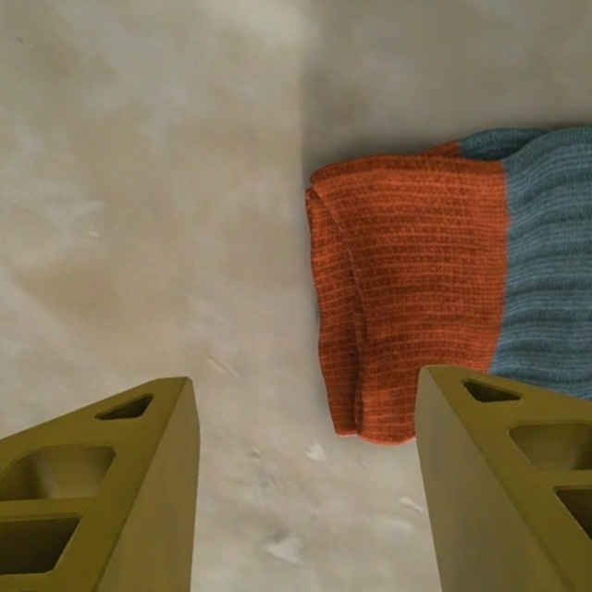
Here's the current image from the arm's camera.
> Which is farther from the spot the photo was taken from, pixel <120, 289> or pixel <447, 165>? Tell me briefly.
From the camera's viewpoint, the farther of pixel <120, 289> and pixel <447, 165> is pixel <120, 289>.
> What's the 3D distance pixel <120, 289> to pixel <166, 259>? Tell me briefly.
The direct distance between pixel <120, 289> and pixel <166, 259> works out to 1.6 centimeters.
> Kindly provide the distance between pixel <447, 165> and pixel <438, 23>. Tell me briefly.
In the real scene, pixel <447, 165> and pixel <438, 23> are separated by 3.5 centimeters, point to point.
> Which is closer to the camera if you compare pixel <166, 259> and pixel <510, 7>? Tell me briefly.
In the depth comparison of pixel <166, 259> and pixel <510, 7>, the closer one is pixel <510, 7>.
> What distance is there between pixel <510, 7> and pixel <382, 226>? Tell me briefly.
Pixel <382, 226> lies at a distance from pixel <510, 7> of about 6.1 centimeters.
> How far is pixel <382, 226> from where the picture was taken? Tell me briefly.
The depth of pixel <382, 226> is 16.8 centimeters.
